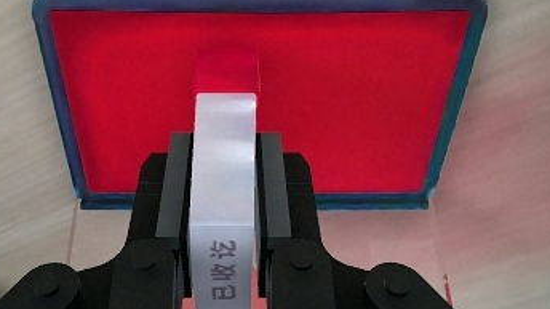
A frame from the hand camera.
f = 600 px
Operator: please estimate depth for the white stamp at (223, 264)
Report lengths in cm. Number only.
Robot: 12.9
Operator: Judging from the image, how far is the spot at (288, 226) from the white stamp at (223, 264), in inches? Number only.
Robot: 0.6
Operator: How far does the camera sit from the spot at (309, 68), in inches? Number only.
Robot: 6.9
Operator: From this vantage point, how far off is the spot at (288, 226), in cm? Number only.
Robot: 13.0
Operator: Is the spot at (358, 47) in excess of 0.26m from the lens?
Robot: no
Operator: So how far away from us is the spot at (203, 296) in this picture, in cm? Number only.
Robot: 13.7
